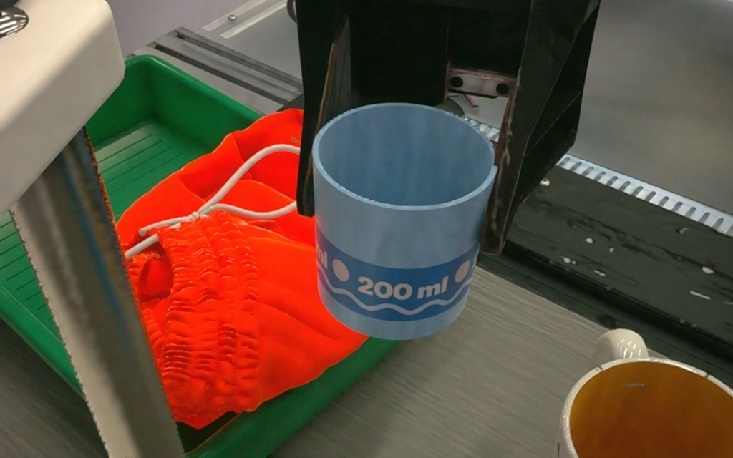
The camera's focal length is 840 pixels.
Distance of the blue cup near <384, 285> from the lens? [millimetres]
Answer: Somewhere near 303 mm.
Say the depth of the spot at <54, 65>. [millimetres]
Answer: 168 mm or so.
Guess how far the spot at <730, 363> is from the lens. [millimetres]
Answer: It's roughly 563 mm from the lens.
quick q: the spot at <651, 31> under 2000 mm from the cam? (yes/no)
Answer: yes
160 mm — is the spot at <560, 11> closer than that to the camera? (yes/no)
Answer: no
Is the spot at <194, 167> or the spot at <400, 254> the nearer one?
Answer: The spot at <400, 254> is in front.
